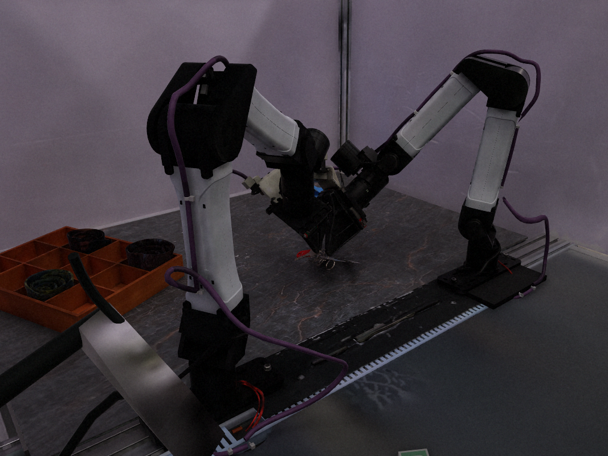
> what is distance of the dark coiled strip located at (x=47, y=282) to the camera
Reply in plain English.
Measured from the camera, the dark coiled strip located at (x=47, y=282) is 1005 millimetres away.
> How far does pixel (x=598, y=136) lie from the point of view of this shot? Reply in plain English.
The distance between the lens and pixel (x=598, y=136) is 1137 millimetres.
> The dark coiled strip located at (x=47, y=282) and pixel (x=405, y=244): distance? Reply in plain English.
A string stretched from the dark coiled strip located at (x=47, y=282) to pixel (x=405, y=244) would measure 757 millimetres.
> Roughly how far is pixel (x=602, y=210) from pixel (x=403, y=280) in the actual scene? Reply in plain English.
Pixel (x=602, y=210) and pixel (x=403, y=280) sit about 493 millimetres from each other.
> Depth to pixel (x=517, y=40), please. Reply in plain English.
The estimated depth of pixel (x=517, y=40) from the camera is 1230 millimetres.
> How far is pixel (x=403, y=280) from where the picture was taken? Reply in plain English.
Seen from the camera, pixel (x=403, y=280) lies at a depth of 1082 millimetres.
